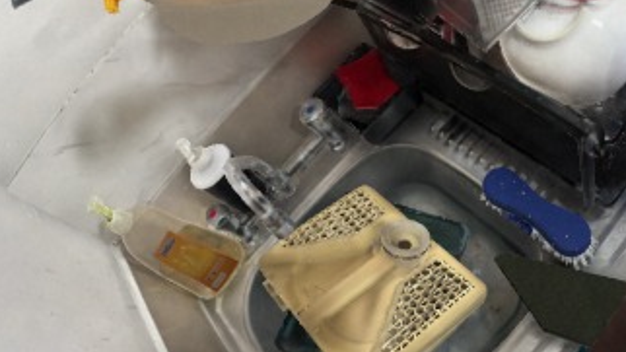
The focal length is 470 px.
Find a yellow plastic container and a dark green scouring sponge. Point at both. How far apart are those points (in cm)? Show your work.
Yellow plastic container: at (333, 302), depth ~ 55.7 cm
Dark green scouring sponge: at (578, 312), depth ~ 45.7 cm
Gap across the image ~ 27.1 cm
Depth gap = 55.7 - 45.7 = 10.0 cm
Distance = sqrt(gap across the image**2 + depth gap**2) = sqrt(27.1**2 + 10.0**2) = 28.9 cm
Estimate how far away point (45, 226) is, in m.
0.54
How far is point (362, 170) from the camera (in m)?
0.74
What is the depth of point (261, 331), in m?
0.70
